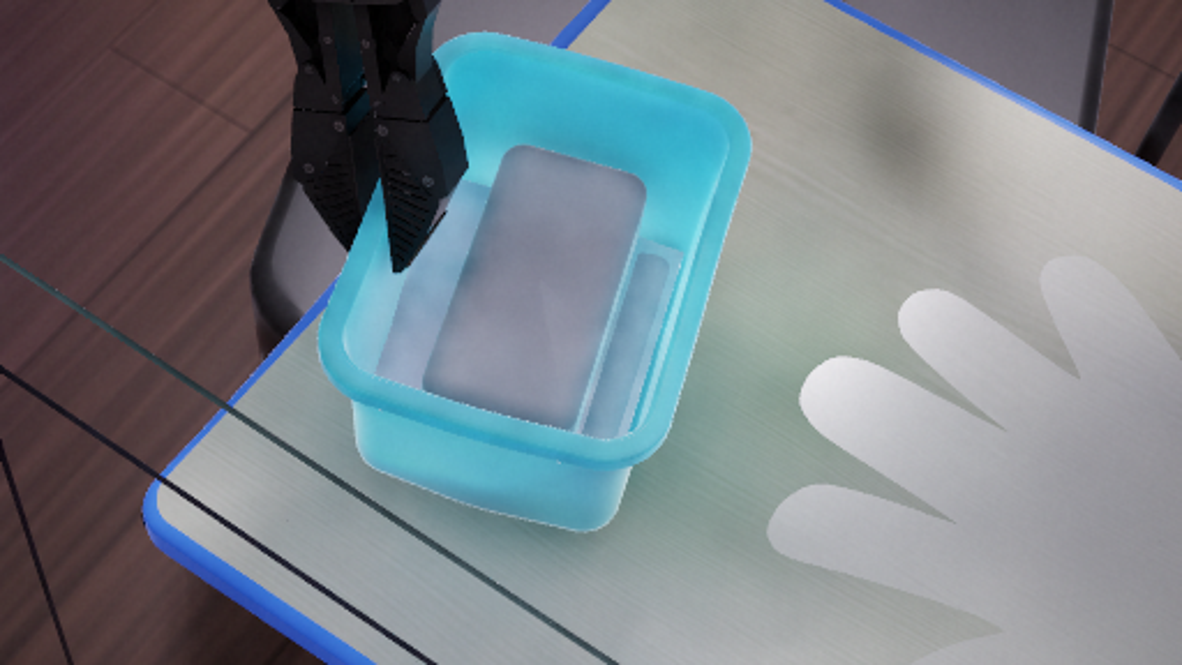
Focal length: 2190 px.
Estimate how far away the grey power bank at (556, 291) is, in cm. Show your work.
True size: about 7.0 cm
Opposite edges: (464, 262), (615, 310)
Apparent size = sqrt((615 - 464)^2 + (310 - 262)^2) = 158 px
Distance from the camera = focal length * true size / apparent size = 2190 * 7.0 / 158 = 97.0 cm
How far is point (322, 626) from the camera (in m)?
0.964
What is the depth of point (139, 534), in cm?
177.3
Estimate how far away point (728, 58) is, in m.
1.146
